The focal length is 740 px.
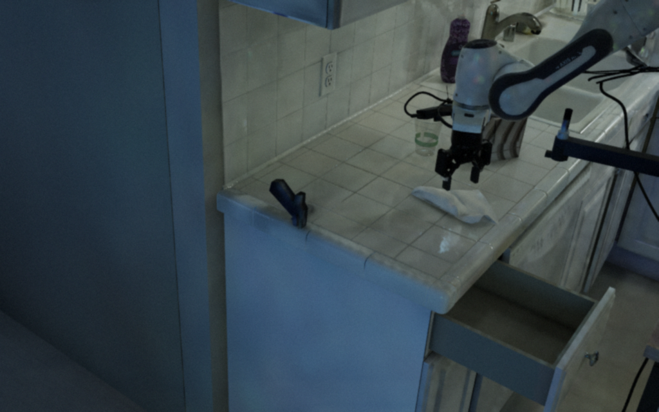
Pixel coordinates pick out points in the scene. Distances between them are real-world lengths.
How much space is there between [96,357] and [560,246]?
152.9 cm

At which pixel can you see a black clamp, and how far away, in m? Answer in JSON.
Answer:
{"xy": [296, 204], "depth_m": 1.661}

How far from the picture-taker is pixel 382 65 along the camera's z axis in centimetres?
225.6

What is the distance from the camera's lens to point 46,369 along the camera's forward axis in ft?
8.28

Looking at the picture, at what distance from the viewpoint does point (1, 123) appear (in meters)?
2.21

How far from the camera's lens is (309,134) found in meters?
2.05

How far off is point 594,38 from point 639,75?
135.5cm

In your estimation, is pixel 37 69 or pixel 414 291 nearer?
pixel 414 291

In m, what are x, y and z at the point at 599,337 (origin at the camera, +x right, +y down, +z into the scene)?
(0.606, 0.294, 1.667)

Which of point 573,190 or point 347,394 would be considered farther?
point 573,190

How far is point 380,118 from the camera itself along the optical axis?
222.2 centimetres

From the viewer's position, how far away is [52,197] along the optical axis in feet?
7.23

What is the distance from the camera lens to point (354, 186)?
73.51 inches

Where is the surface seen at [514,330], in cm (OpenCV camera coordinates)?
(42.4, 28.5, 170.3)

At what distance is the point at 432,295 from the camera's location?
60.00 inches

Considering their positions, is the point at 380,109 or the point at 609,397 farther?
the point at 609,397

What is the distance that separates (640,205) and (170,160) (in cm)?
207.2

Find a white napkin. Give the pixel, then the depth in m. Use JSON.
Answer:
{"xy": [464, 200], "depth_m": 1.826}

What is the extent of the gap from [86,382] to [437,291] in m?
1.48

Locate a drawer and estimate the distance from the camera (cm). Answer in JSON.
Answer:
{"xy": [522, 337], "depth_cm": 168.4}
